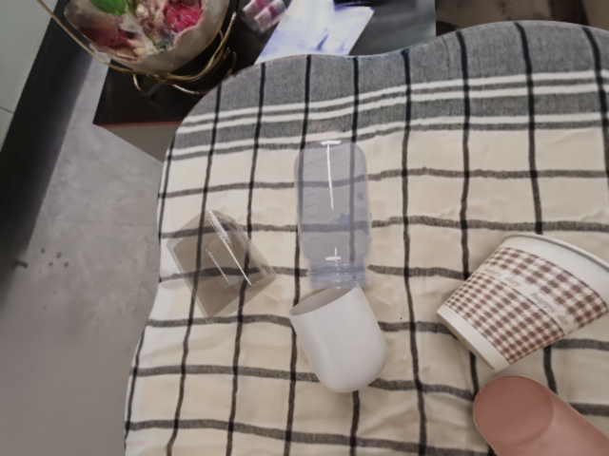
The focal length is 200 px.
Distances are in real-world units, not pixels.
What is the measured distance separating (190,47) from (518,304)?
1.653ft

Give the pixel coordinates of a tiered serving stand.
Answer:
(186,24)

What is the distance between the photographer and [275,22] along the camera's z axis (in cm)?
38.4

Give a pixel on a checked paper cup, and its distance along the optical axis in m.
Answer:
(555, 277), 0.129 m

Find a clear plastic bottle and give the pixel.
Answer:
(332, 231)

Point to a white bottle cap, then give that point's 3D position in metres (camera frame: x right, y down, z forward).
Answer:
(354, 355), at (0.035, 0.088, 0.135)

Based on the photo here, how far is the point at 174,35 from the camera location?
0.307m

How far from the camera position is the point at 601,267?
0.398ft

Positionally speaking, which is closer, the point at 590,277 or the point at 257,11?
the point at 590,277

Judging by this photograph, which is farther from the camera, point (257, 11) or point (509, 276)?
point (257, 11)

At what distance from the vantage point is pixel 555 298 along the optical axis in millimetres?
127

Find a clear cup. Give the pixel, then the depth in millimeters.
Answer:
(201, 251), 170 millimeters

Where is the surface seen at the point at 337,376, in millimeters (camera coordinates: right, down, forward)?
(23, 104, 137)

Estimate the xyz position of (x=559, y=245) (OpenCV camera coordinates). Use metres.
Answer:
(0.174, 0.012, 0.134)

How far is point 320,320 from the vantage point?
0.140 m

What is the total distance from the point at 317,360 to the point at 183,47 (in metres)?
0.453

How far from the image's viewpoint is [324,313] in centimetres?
14.0

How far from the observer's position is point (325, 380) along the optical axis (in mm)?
143

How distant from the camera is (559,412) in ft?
0.407

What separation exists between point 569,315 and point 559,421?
0.212 feet
